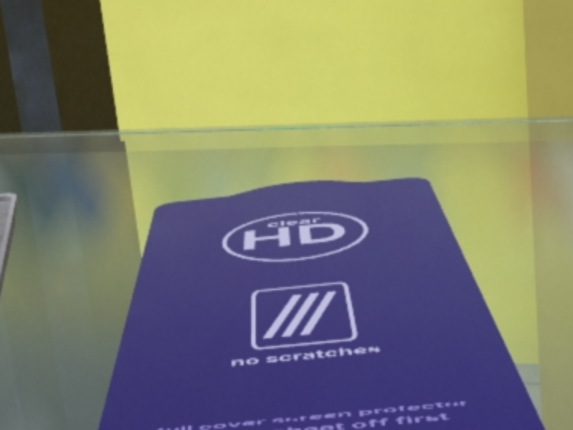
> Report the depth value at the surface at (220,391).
20.6 centimetres
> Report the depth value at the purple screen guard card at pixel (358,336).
22.2 centimetres
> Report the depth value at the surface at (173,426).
19.5 centimetres
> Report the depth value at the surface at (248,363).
21.6 centimetres
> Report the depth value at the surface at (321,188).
31.5 centimetres
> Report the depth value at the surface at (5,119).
98.2 centimetres
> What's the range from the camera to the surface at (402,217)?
28.5 centimetres
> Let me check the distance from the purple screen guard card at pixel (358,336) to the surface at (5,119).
80.5 centimetres
